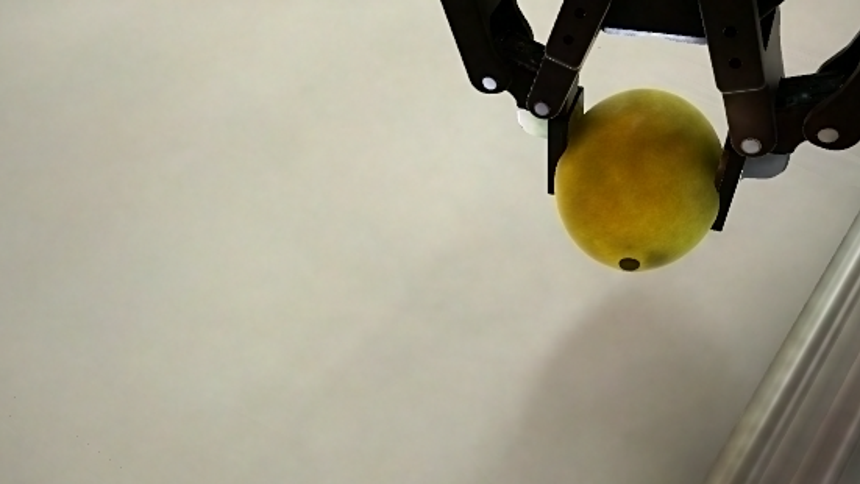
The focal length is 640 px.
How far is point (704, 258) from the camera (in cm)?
27.4
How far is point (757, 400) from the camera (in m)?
0.235
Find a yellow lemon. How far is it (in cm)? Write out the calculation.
Location: (632, 142)
Edges: (632, 271), (642, 87)
Apparent size = sqrt((642 - 632)^2 + (271 - 87)^2) = 184 px
Actual size ≈ 6.3 cm
Distance = focal length * actual size / apparent size = 640 * 6.3 / 184 = 21.9 cm
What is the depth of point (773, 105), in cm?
17.9
